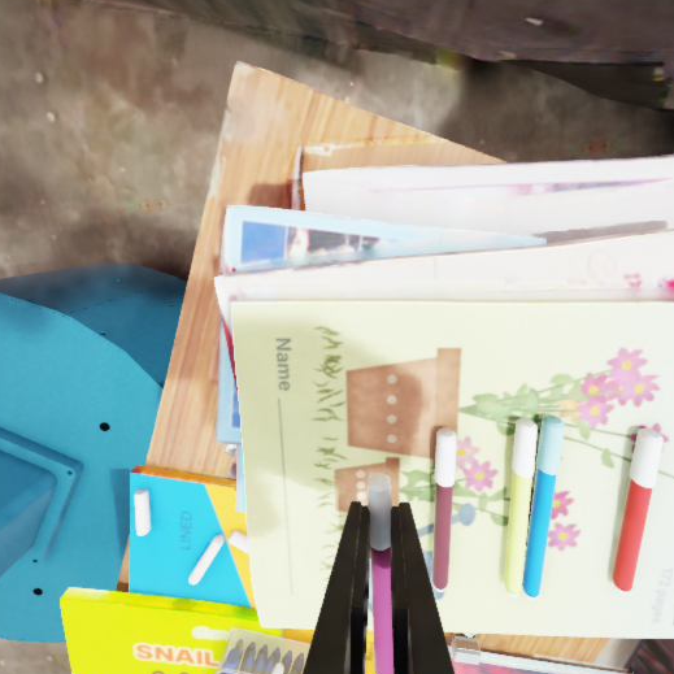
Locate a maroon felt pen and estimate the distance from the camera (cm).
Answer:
[442,525], 15.5 cm

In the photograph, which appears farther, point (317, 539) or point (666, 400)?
point (317, 539)

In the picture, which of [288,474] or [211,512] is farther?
[211,512]

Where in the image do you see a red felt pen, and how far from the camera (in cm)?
(646,462), 12.8 cm

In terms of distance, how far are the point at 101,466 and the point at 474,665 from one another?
0.490m

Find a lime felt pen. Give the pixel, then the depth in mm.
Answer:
(512, 583), 163 mm

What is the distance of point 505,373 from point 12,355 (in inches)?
22.91

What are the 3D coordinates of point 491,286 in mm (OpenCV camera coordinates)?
(69, -24, 125)

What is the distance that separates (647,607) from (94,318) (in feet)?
1.878

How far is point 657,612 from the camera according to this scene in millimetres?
167

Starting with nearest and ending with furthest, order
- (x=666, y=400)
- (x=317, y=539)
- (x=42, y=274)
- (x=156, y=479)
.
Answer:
(x=666, y=400) < (x=317, y=539) < (x=156, y=479) < (x=42, y=274)

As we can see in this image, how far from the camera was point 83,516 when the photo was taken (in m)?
0.558

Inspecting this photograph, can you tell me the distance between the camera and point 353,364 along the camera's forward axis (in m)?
0.140

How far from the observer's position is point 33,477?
0.505 m

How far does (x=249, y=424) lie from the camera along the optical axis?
0.159 metres

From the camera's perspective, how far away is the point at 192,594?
33.2cm

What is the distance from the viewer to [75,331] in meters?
0.447

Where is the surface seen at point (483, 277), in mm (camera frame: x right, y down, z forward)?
(66, -28, 124)

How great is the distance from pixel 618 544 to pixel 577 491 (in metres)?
0.034

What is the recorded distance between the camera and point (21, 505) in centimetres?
48.4
